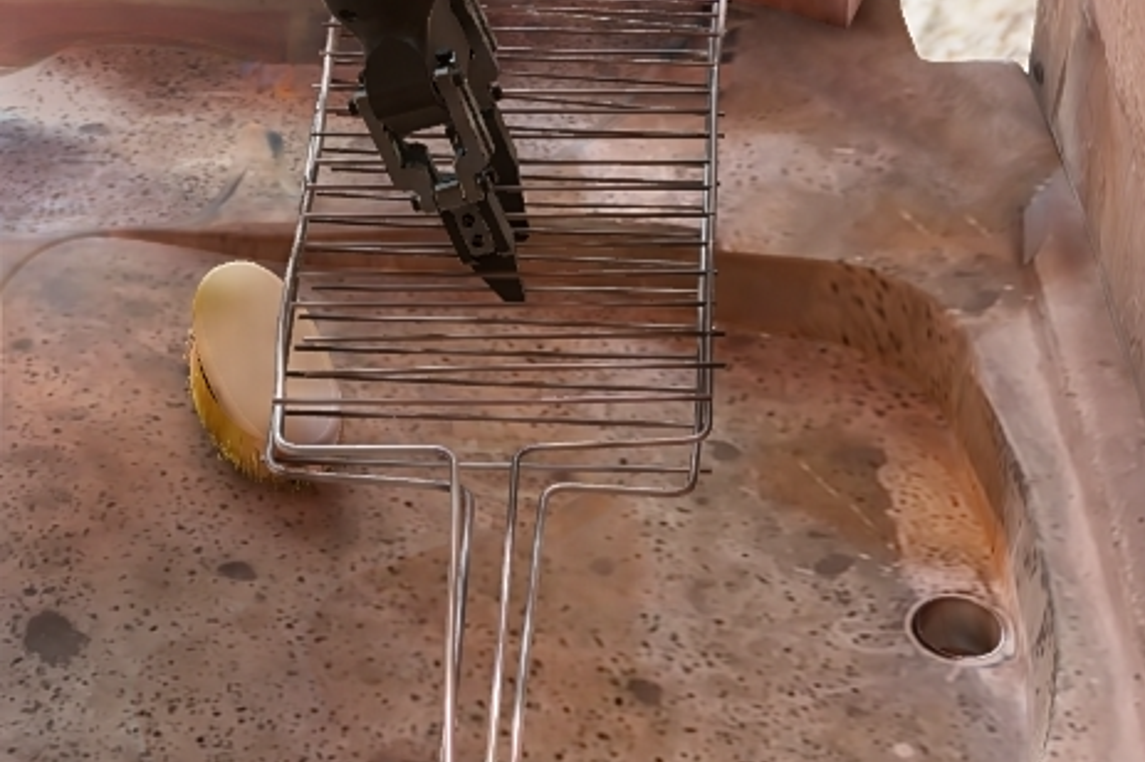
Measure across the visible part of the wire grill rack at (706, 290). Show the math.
Real size ≈ 16.9 cm
Edge pixels: (277, 335), (711, 388)
Apparent size = √((711 − 277)² + (388 − 335)²) = 437 px
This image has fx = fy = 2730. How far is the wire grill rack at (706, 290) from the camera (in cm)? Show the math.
Depth = focal length × real size ÷ apparent size = 2730 × 16.9 ÷ 437 = 105.6 cm
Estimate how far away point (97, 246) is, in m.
1.262
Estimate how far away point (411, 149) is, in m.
1.025
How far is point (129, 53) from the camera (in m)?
1.390
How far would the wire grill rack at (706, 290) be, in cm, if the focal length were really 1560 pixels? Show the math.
Depth = focal length × real size ÷ apparent size = 1560 × 16.9 ÷ 437 = 60.3 cm
